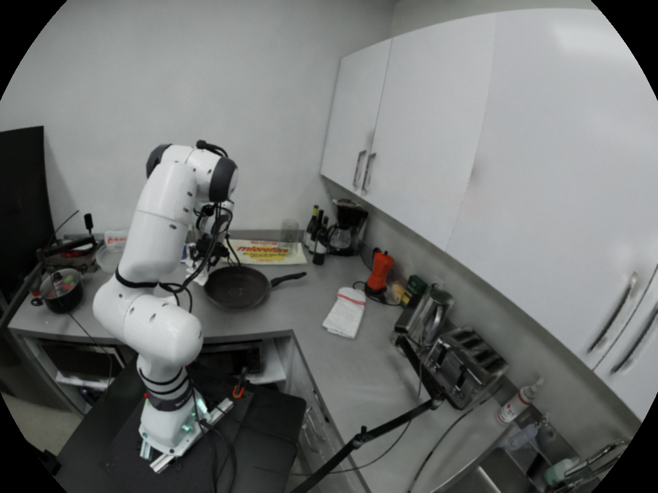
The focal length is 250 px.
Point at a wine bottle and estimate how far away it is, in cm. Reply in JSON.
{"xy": [319, 244], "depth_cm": 142.9}
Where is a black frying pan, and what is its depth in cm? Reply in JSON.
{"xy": [234, 290], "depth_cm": 111.9}
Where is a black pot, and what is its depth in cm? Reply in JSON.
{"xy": [69, 300], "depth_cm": 63.7}
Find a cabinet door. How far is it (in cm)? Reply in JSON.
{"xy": [362, 95], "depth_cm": 105.1}
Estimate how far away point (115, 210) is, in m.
1.113
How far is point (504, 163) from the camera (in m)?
0.485
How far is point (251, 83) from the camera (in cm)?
113.2
